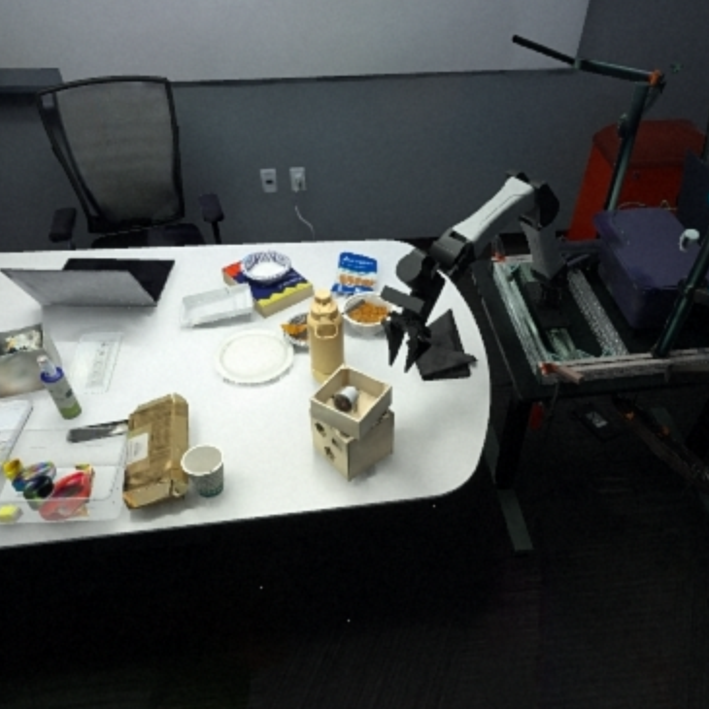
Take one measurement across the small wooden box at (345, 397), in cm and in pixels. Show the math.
True size ≈ 14.5 cm
Edges: (322, 386), (380, 415)
Apparent size = sqrt((380 - 322)^2 + (415 - 386)^2) = 65 px
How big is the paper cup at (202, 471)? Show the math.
True size ≈ 11.6 cm
Edges: (202, 445), (202, 496)
Apparent size = 496 - 445 = 51 px
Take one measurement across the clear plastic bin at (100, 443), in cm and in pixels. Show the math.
True size ≈ 21.2 cm
Edges: (38, 429), (41, 522)
Apparent size = sqrt((41 - 38)^2 + (522 - 429)^2) = 93 px
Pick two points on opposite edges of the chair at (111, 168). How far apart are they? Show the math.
True size ≈ 44.1 cm
Edges: (69, 178), (180, 154)
Apparent size = sqrt((180 - 69)^2 + (178 - 154)^2) = 114 px
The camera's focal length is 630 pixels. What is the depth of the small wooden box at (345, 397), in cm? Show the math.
Depth = focal length * true size / apparent size = 630 * 14.5 / 65 = 140.5 cm
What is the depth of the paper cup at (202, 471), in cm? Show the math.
Depth = focal length * true size / apparent size = 630 * 11.6 / 51 = 143.3 cm
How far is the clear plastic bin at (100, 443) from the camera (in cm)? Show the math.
Depth = focal length * true size / apparent size = 630 * 21.2 / 93 = 143.6 cm
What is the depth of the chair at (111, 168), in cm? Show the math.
Depth = focal length * true size / apparent size = 630 * 44.1 / 114 = 243.7 cm
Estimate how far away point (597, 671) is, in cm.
191.6
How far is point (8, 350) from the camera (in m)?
1.575
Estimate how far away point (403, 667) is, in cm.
192.1
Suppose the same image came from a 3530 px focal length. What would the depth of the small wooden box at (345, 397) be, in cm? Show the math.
Depth = focal length * true size / apparent size = 3530 * 14.5 / 65 = 787.5 cm
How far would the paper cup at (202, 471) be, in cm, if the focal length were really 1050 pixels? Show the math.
Depth = focal length * true size / apparent size = 1050 * 11.6 / 51 = 238.8 cm
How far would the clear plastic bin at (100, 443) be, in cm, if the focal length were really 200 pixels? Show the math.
Depth = focal length * true size / apparent size = 200 * 21.2 / 93 = 45.6 cm
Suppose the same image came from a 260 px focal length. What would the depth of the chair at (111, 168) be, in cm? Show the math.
Depth = focal length * true size / apparent size = 260 * 44.1 / 114 = 100.6 cm
